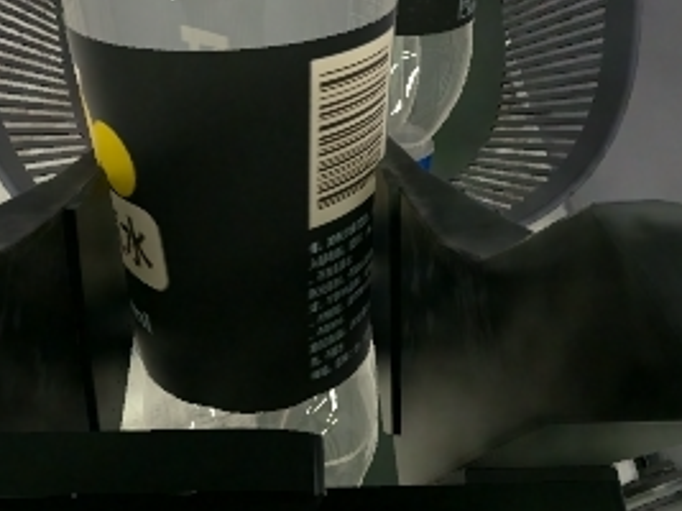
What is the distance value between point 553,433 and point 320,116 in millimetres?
59

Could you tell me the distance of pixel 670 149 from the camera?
437mm

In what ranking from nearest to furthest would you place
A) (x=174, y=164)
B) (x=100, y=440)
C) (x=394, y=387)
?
(x=100, y=440), (x=174, y=164), (x=394, y=387)

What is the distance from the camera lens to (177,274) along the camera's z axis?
0.116 meters

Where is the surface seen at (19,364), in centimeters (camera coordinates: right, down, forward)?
(-4.3, 1.4, 8.4)

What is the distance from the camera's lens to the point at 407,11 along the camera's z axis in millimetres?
267

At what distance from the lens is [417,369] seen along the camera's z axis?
10.5cm

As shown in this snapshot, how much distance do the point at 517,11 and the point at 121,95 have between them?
27.0cm

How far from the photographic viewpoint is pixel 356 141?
11.0 cm

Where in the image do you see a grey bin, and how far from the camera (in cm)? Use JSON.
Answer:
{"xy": [563, 182], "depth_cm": 24.6}

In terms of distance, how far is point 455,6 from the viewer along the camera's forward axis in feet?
0.886

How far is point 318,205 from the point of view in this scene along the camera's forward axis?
0.111 meters

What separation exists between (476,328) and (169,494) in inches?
1.78

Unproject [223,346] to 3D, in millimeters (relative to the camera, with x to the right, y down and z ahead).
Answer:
(-23, 17, 125)

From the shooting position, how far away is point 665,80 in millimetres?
412

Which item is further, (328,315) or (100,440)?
(328,315)

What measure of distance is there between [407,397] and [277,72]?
0.060 metres

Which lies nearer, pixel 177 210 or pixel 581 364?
pixel 581 364
